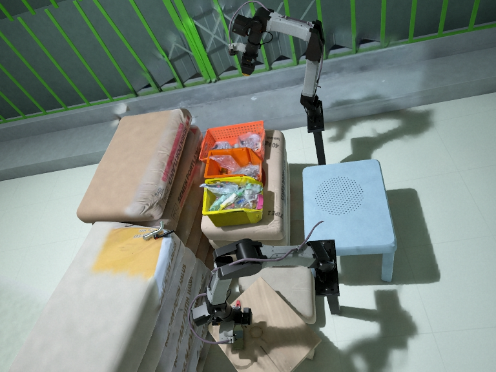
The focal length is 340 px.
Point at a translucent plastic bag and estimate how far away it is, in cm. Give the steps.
Pixel: (221, 161)
Edges: (209, 155), (240, 166)
Size in the image = √((240 − 209)² + (166 − 155)²) = 33 px
True size ≈ 15.0 cm
Depth = focal length × true size / size in the image = 340 × 15.0 / 33 = 154.5 cm
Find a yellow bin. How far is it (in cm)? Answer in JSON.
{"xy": [243, 216], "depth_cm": 135.3}
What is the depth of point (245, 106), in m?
2.487
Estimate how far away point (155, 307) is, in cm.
117.4
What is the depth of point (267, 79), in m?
2.448
